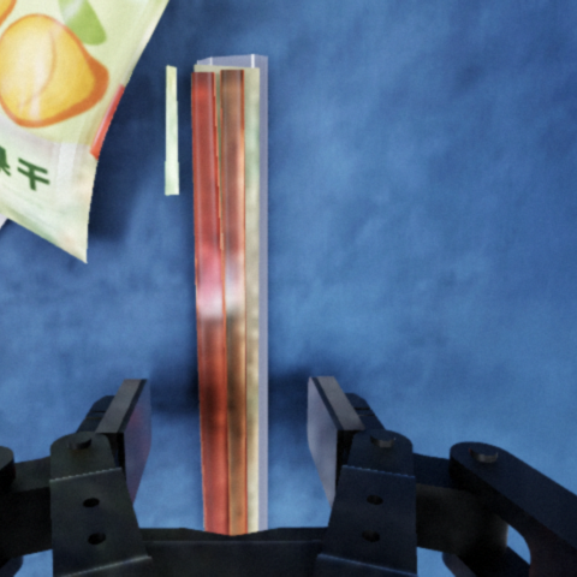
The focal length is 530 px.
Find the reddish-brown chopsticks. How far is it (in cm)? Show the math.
Location: (221, 191)
Edges: (195, 294), (267, 294)
Apparent span = 267 − 195 = 72 px
Actual span ≈ 2.2 cm
Distance from the camera = focal length × actual span ÷ apparent span = 530 × 2.2 ÷ 72 = 16.2 cm
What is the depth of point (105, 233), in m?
0.157
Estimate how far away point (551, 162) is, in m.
0.152
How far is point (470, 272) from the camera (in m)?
0.159
